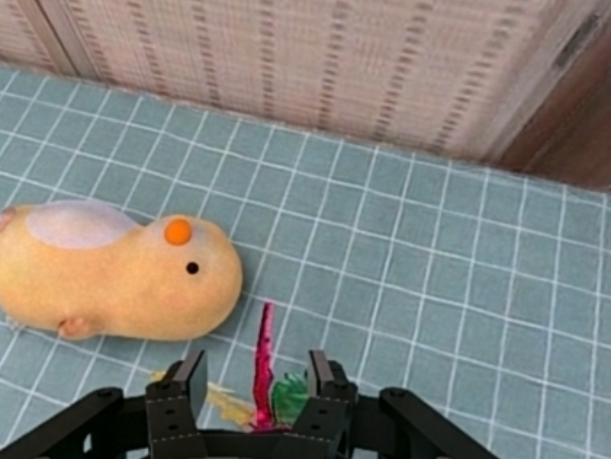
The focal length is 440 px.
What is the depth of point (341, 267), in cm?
42.0
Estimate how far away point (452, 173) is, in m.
0.456
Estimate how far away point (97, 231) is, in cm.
34.0
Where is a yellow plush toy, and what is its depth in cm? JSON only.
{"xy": [176, 278], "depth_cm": 32.5}
